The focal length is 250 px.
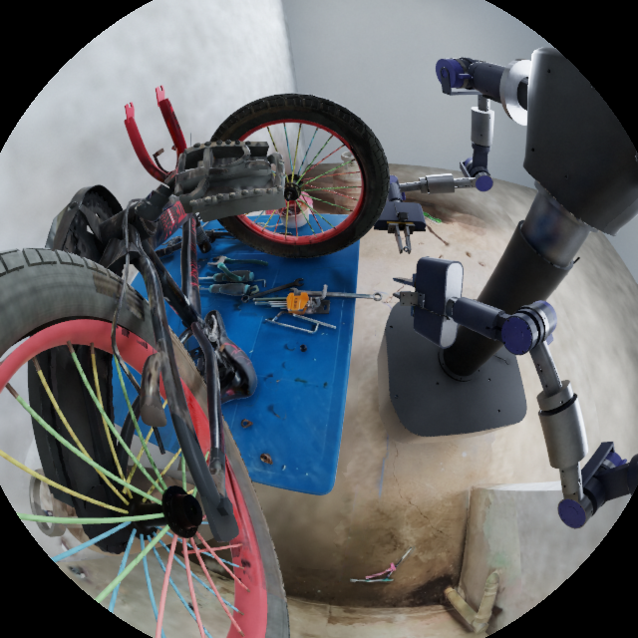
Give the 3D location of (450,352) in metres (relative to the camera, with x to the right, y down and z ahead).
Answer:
(0.457, 0.116, 0.777)

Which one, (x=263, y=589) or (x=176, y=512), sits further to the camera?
(x=263, y=589)

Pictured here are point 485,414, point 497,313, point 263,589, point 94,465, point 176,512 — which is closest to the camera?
point 94,465

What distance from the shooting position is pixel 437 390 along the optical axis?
2.576 ft

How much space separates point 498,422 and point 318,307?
774 mm

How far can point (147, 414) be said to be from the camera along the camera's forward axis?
13.3cm

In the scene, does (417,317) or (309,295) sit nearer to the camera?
(417,317)

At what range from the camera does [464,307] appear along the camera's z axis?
0.346 metres

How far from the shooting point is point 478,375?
0.790 metres

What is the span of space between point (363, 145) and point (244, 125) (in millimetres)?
232

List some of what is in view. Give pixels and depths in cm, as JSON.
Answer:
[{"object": "green handled pliers", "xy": [218, 264], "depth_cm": 66.5}, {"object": "bicycle wheel", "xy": [378, 190], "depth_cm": 47.4}]

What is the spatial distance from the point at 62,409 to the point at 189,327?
300 mm

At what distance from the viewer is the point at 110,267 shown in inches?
7.30

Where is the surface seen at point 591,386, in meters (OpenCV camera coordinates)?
(1.958, 0.483, 0.945)

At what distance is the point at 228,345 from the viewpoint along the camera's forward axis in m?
0.480

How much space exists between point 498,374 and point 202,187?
3.464 ft

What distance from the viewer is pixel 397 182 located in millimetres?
731

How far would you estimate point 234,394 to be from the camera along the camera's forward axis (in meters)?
0.465
